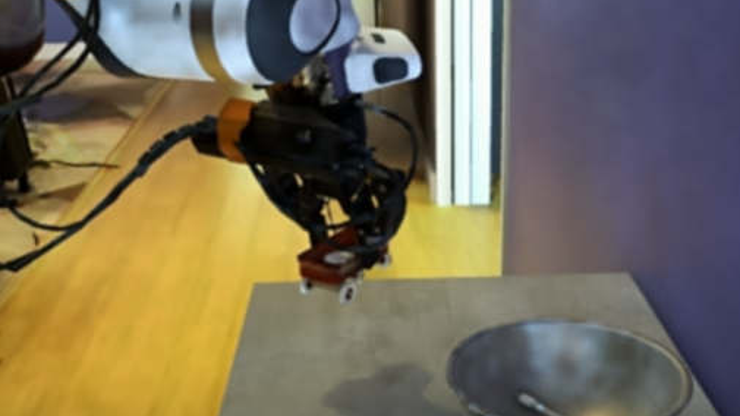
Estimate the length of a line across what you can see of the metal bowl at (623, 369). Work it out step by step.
Physical span ≈ 17.5 cm
Edge pixels: (459, 401), (688, 401)
Apparent span = 688 − 459 = 229 px
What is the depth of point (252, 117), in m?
0.807
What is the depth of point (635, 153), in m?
1.162
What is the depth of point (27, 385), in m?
2.494
